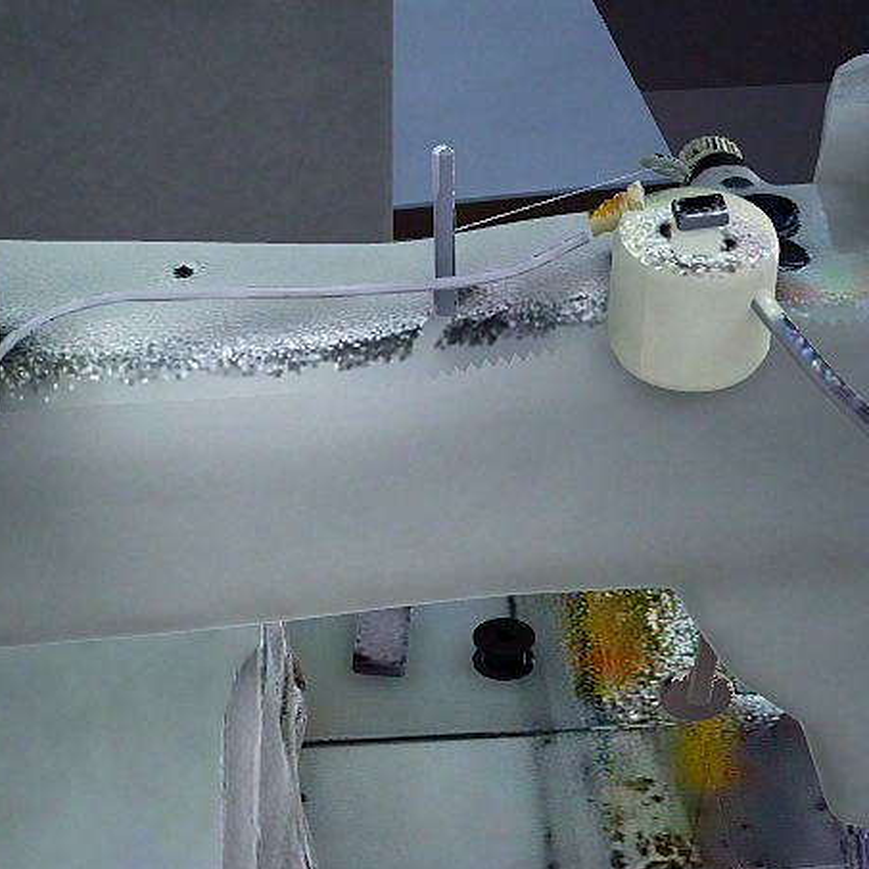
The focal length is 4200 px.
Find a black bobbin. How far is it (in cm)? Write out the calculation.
Location: (509, 664)
Endpoints: (477, 649), (530, 649)
Size in pixels = 530 - 477 = 53 px
True size ≈ 1.5 cm
Distance from the camera = focal length * true size / size in pixels = 4200 * 1.5 / 53 = 118.9 cm
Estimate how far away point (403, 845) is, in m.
1.131
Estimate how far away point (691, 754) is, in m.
1.160
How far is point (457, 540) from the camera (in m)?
0.969
